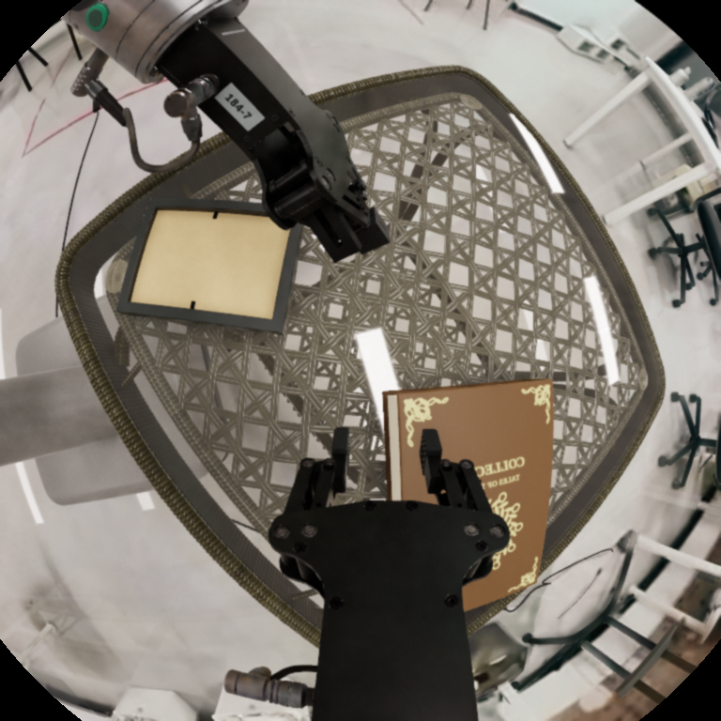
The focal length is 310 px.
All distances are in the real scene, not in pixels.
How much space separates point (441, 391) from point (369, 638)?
17.8 cm

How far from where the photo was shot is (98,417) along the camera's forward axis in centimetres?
47.3

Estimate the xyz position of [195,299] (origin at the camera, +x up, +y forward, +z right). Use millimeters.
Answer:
(51, 232, -136)

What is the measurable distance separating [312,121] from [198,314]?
0.572 feet

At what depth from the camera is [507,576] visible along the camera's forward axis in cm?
22.7

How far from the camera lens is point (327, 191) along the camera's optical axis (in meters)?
0.10

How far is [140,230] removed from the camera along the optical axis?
0.22 meters

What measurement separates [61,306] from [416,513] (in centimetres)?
34.9

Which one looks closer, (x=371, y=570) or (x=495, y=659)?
(x=371, y=570)

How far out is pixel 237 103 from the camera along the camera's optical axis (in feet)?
0.27

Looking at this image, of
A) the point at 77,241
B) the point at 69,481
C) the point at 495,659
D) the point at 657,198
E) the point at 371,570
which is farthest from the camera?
the point at 657,198

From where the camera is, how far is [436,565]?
8.7cm

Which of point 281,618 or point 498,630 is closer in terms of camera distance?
point 281,618

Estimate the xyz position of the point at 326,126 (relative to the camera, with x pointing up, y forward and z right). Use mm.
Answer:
(113, 122, -17)

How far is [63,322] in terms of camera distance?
1.701ft

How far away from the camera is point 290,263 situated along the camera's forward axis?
0.24 metres

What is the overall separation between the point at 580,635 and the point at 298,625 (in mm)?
1850
